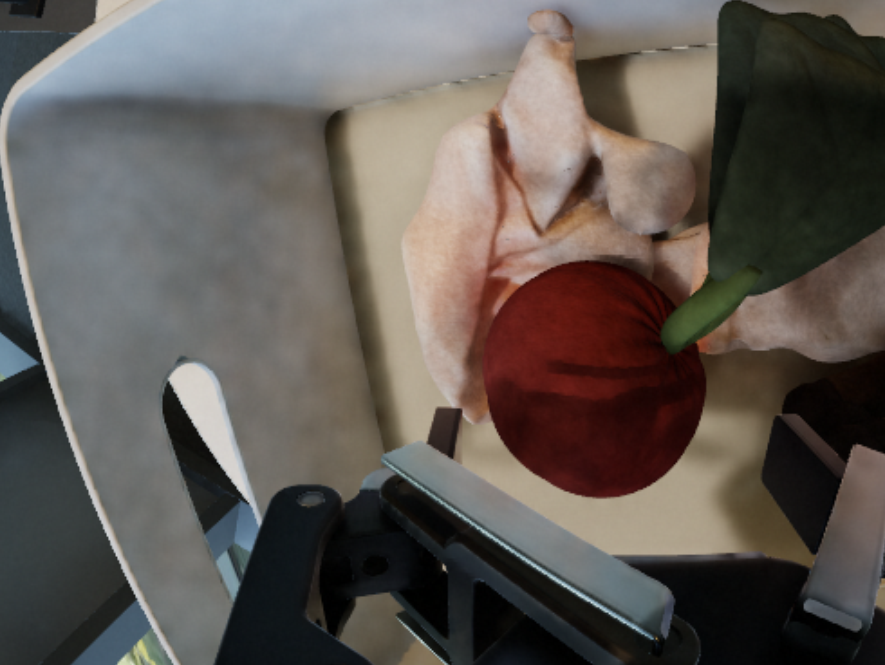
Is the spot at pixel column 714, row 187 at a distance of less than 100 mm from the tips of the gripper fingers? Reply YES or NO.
YES
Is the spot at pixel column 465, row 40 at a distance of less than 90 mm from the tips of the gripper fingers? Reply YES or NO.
NO
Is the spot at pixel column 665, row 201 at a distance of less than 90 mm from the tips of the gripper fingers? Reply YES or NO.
YES
